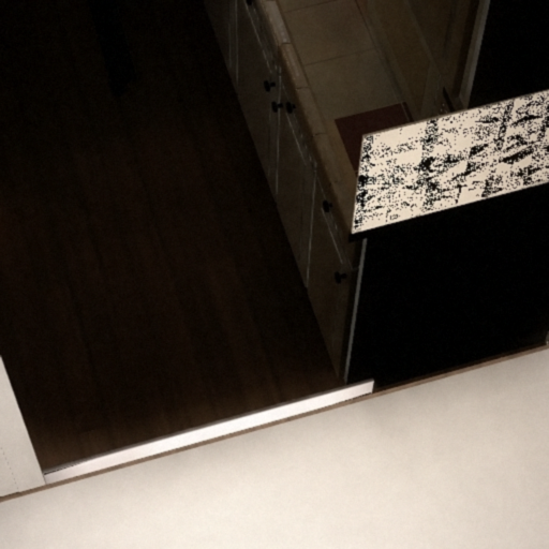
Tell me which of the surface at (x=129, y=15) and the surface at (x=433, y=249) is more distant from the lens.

surface at (x=129, y=15)

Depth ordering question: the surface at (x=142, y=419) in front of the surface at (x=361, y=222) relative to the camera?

no

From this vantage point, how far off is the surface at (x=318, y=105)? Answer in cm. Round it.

324

